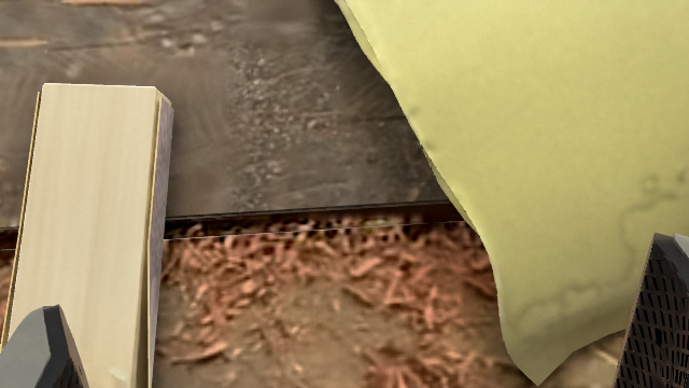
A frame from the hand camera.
Q1. Is point [449, 259] leftward or rightward of the gripper?
A1. right

Q2. lateral offset of point [65, 157] from the end effector's fingertips. Answer in inches. Count left as positive.
A2. +4.5

Q3. How far forward along the gripper's pointing direction does point [174, 240] sit relative to the gripper's fingertips? Answer in inches.
A3. 5.8

Q4. How far does the hand have to reach forward to get level with point [449, 259]? Answer in inches.
A4. 5.3

Q5. You're trying to reach point [174, 240]. Move left or right?
A5. left

Q6. Teleop check — nudging the hand 3 inches forward, would it still be short of point [65, 157]? Write 1 for yes and 0 for no.
A6. 1

